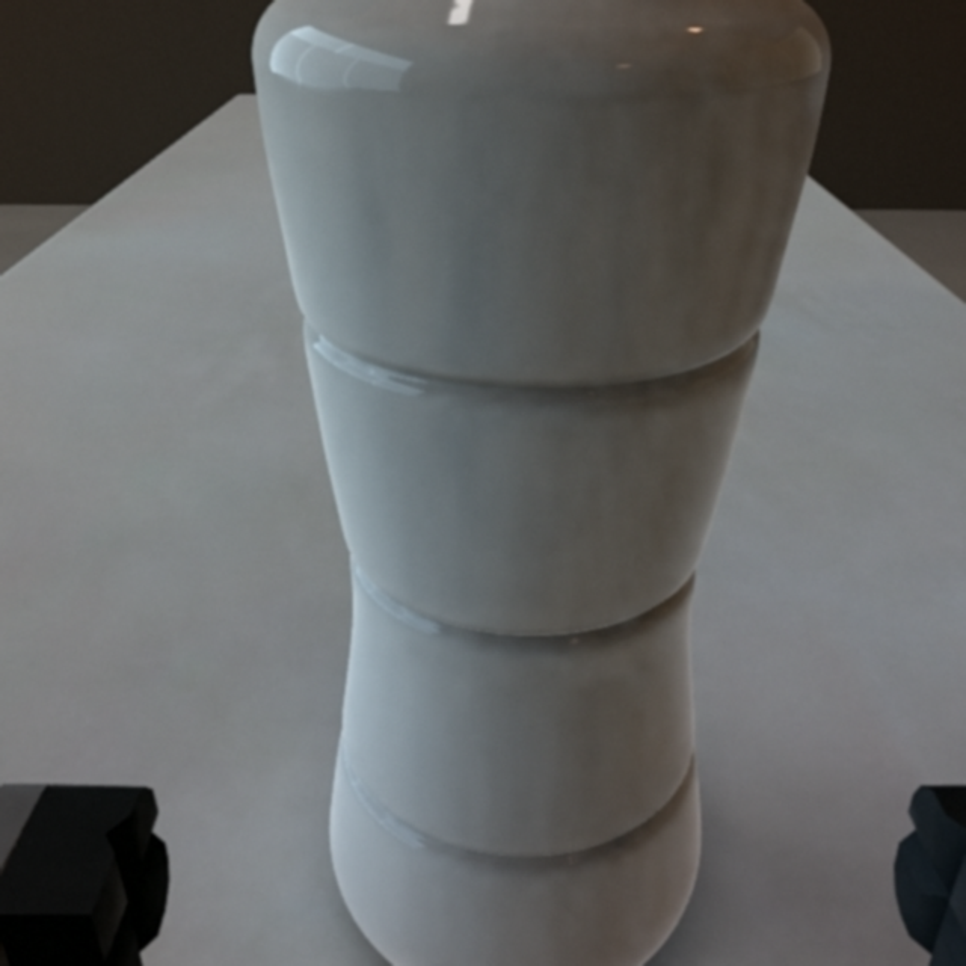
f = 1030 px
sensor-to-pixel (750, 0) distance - 10 cm
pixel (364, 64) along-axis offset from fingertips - 3 cm
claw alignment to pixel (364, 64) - left: 2 cm / up: 7 cm
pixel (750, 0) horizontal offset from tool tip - right: 2 cm
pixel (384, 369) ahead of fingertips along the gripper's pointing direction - 3 cm
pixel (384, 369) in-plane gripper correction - left: 2 cm / up: 4 cm
